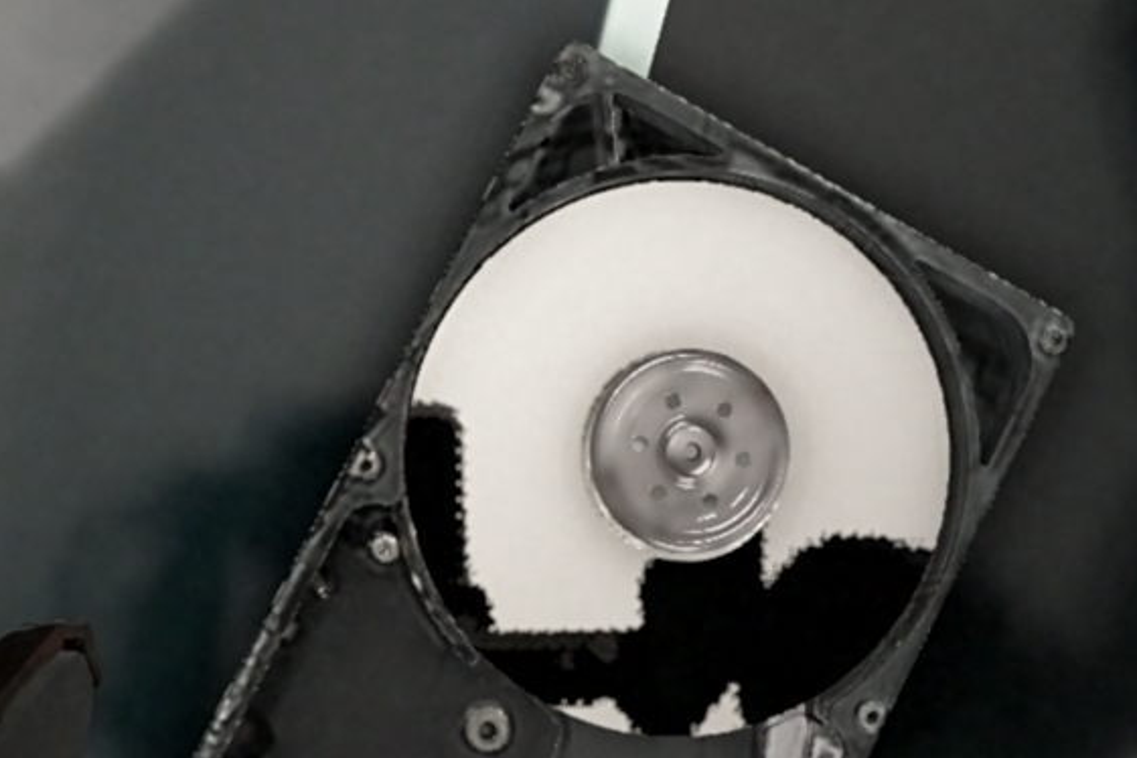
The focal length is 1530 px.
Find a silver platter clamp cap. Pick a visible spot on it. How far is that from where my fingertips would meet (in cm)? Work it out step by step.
Where the fingertips would meet: pixel (677, 637), depth: about 11.2 cm
Silver platter clamp cap: pixel (675, 459), depth: about 17.5 cm
Ahead = object depth - fingertip depth = 17.5 - 11.2 = 6.3 cm
Right of the fingertips: about 0.1 cm
Down from the fingertips: about -1.1 cm
Straight-line distance = sqrt(ahead^2 + right^2 + down^2) = sqrt(6.3^2 + 0.1^2 + (-1.1)^2) = 6.4 cm
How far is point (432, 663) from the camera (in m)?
0.176
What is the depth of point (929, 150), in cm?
19.0
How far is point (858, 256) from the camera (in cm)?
18.2
